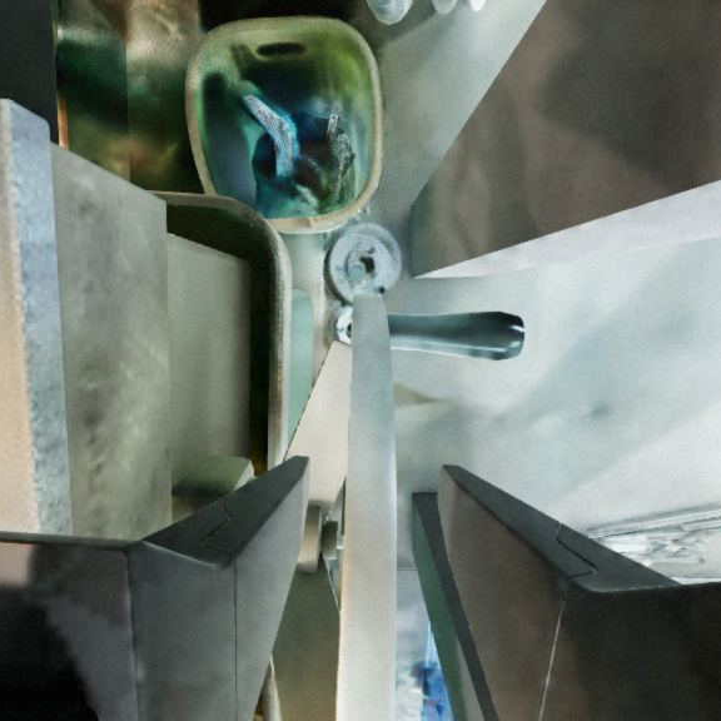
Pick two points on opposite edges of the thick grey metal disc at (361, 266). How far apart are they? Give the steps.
Real size ≈ 12.9 cm
Opposite edges: (324, 278), (390, 257)
Apparent size = √((390 - 324)² + (278 - 257)²) = 69 px
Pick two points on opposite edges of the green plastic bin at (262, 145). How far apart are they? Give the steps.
Real size ≈ 26.2 cm
Opposite edges: (187, 124), (382, 124)
Apparent size = 382 - 187 = 195 px
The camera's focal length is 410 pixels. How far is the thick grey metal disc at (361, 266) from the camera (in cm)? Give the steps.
Distance = focal length × real size / apparent size = 410 × 12.9 / 69 = 76.7 cm
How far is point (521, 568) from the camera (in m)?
0.062
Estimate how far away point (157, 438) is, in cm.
16.6
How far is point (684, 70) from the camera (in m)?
0.150
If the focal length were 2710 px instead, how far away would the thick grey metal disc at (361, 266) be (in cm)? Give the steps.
Distance = focal length × real size / apparent size = 2710 × 12.9 / 69 = 506.7 cm
